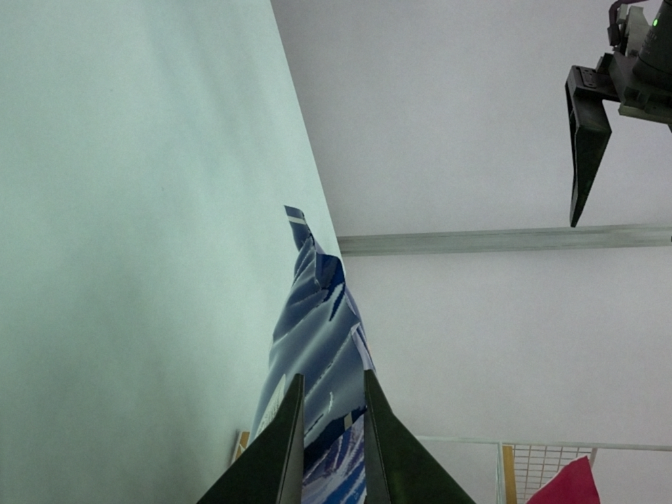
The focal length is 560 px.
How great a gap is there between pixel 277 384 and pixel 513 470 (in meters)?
0.294

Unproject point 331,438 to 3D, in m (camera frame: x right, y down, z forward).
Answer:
(-0.001, 0.055, 0.165)

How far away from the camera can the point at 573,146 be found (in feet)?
1.386

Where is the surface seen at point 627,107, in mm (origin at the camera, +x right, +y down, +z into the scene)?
(188, -93, 360)

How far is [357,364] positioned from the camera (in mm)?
181

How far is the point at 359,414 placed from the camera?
0.524 ft

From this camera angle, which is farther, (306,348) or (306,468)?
(306,348)

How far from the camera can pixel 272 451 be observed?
0.137m

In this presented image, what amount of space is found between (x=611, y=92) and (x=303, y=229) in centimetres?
26.3

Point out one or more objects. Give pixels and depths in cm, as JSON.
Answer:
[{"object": "shelf", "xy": [510, 495], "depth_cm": 44.4}]

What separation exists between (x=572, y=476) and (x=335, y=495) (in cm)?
23.8

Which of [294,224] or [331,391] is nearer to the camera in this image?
[331,391]

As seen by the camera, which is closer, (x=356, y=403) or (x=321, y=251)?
(x=356, y=403)

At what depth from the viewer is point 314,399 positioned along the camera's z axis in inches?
7.59

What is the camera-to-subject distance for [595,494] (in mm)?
372

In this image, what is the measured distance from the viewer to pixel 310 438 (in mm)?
176

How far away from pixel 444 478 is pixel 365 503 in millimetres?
197

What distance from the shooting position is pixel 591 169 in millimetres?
383
